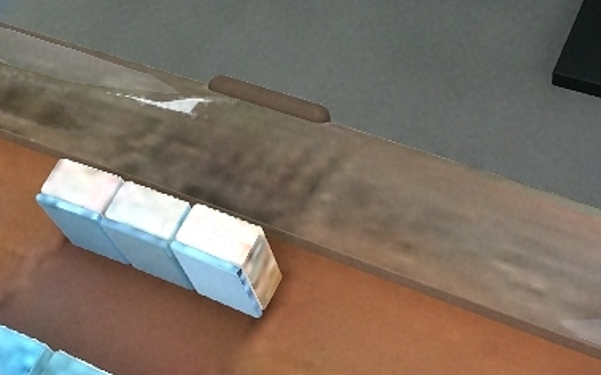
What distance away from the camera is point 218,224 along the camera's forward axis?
0.417 meters

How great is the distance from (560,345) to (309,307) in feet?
0.341

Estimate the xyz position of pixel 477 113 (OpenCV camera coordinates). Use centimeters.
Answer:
(23.3, -9.7, 138.8)

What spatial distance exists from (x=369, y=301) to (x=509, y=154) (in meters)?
0.944

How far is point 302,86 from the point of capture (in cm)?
145.8

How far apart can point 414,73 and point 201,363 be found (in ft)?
3.414

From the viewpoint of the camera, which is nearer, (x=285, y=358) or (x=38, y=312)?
(x=285, y=358)

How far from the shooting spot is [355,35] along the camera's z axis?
1.485m

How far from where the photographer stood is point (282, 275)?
1.488 ft

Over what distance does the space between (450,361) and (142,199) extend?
0.142 metres

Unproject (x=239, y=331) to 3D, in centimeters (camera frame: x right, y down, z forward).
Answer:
(-2.6, 6.1, 44.5)

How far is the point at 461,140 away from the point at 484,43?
157 mm

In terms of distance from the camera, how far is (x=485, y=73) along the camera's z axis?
1.416 meters

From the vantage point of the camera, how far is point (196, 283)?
0.442 m

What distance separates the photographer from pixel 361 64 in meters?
1.459

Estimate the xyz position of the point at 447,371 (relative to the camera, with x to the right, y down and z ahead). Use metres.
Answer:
(0.059, 0.074, 0.421)

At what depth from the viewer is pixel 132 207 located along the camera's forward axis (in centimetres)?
42.8

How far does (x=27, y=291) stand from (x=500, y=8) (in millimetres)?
1110

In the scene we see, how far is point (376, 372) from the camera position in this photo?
42.5 centimetres
